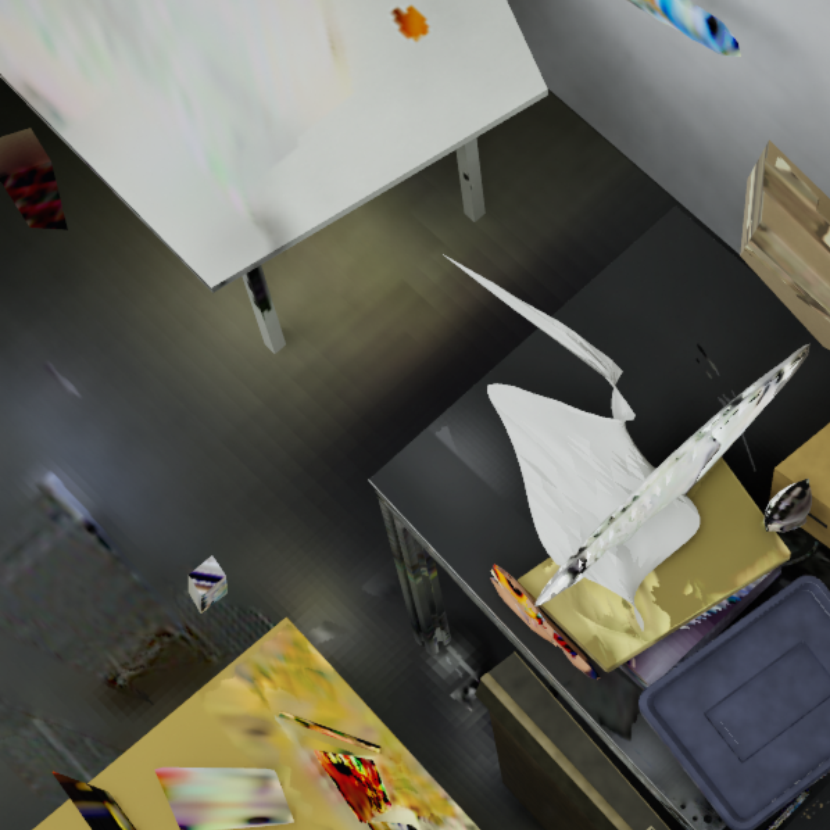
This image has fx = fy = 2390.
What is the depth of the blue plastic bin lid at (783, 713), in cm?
349.6
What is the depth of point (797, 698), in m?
3.547
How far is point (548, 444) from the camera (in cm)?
359.6
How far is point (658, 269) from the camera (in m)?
3.856
